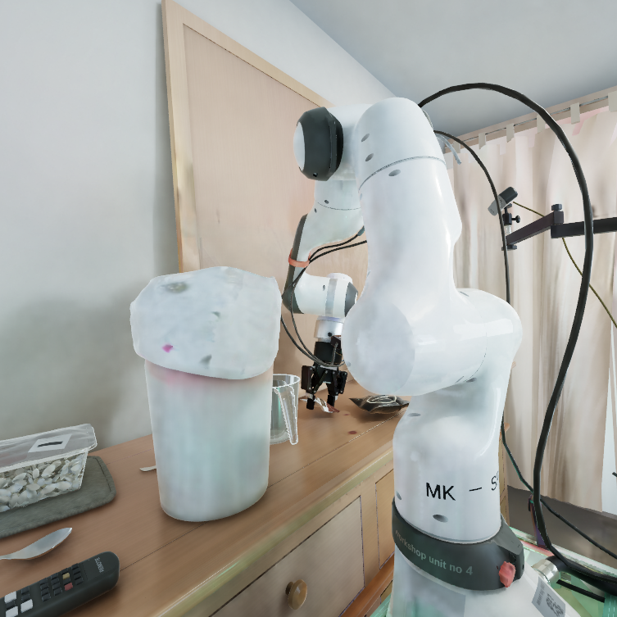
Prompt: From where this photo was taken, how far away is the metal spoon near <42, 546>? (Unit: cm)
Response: 43.8

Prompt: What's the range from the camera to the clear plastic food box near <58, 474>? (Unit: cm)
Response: 53.9

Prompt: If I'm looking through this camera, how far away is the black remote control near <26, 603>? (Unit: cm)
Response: 33.2

